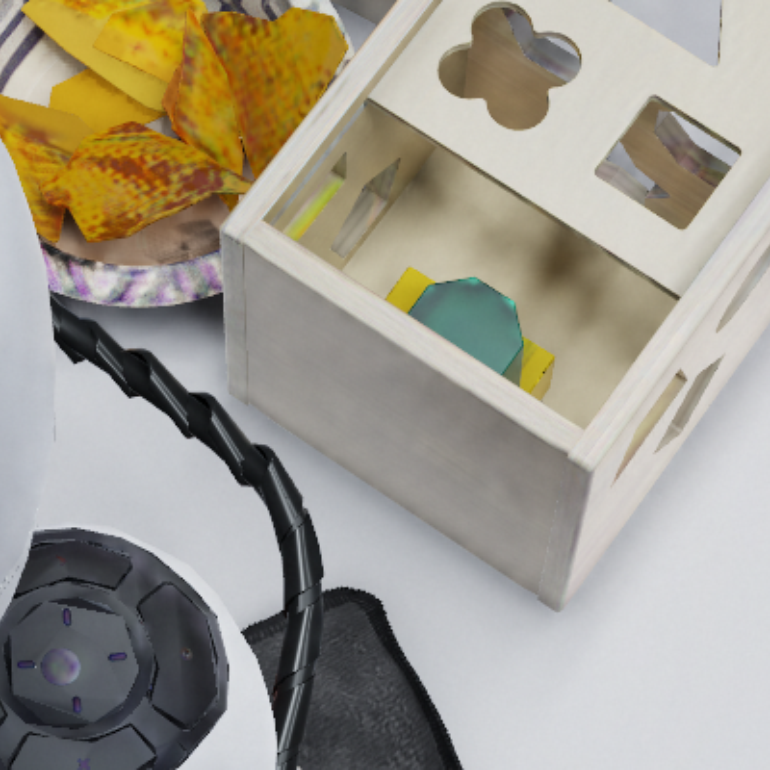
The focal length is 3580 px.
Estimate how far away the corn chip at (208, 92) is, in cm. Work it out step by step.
Actual size ≈ 1.9 cm
Edge pixels: (177, 99), (229, 88)
Size in pixels = sqrt((229 - 177)^2 + (99 - 88)^2) = 53 px
Distance = focal length * actual size / size in pixels = 3580 * 1.9 / 53 = 128.3 cm
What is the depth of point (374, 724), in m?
1.172
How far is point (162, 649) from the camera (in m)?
0.830
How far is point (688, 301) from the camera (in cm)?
109.2
